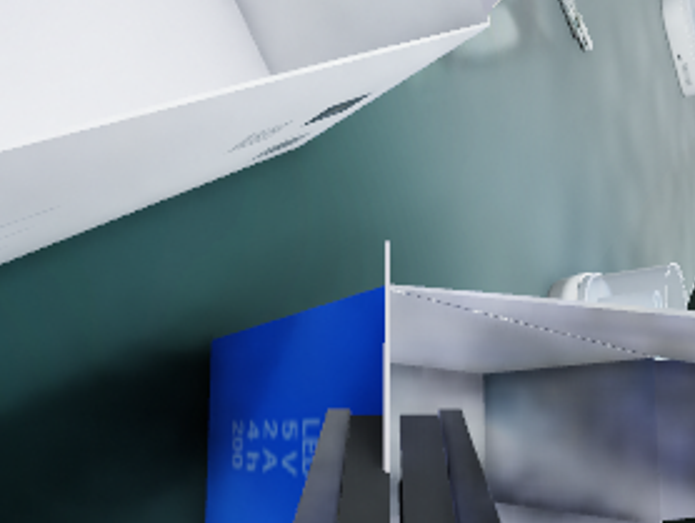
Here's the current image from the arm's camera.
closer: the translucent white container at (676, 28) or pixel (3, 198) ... Pixel (3, 198).
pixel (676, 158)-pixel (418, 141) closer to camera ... Pixel (418, 141).
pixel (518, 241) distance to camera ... 0.41 m.
